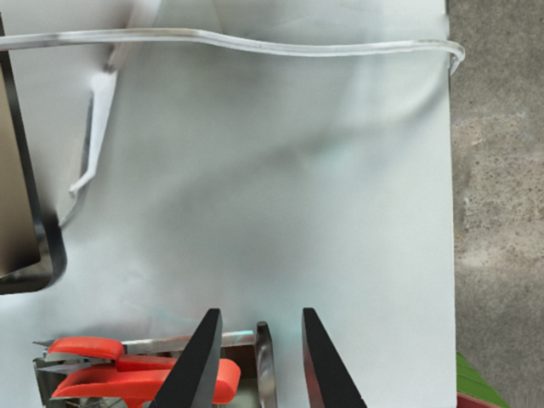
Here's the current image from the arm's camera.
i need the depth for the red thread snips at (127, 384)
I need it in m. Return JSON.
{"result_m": 0.160}
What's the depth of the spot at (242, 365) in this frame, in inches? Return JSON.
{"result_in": 8.5}
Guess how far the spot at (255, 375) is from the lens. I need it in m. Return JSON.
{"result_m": 0.217}
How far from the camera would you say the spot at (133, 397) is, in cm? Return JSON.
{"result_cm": 16.3}
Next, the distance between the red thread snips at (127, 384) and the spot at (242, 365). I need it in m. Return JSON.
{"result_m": 0.081}
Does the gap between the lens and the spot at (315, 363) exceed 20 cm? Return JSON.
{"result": false}
